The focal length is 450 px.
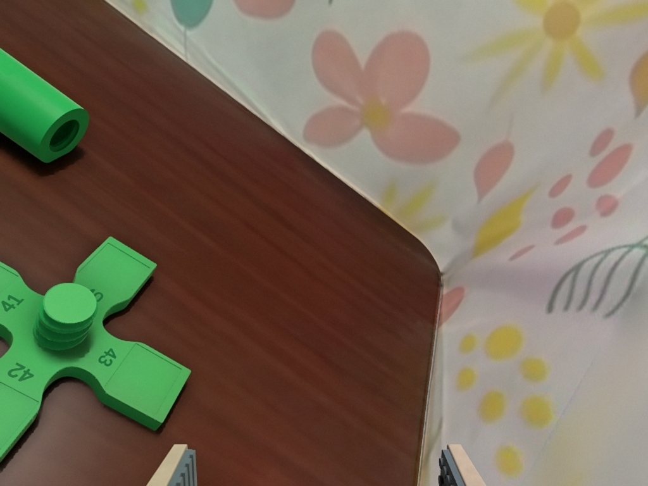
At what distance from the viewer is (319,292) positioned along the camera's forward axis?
1.173ft

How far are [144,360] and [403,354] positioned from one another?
0.208 m

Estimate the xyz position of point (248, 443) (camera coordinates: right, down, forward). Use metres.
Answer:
(-0.042, 0.112, 0.250)

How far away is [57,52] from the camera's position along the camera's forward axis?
0.361m

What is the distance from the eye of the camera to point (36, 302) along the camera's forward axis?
22.3 centimetres

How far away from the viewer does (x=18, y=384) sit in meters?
0.198

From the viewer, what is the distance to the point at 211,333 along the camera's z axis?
0.920ft

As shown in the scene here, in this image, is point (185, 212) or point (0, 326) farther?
point (185, 212)

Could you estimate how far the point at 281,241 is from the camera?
37.0cm

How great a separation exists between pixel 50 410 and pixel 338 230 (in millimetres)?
271

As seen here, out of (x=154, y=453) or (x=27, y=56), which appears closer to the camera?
(x=154, y=453)

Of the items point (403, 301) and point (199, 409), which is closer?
point (199, 409)

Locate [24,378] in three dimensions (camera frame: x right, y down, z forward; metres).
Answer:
(-0.133, 0.061, 0.201)

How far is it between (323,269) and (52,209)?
0.199 meters

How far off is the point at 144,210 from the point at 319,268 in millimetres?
143

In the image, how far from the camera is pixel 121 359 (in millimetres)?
229

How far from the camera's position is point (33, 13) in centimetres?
37.4
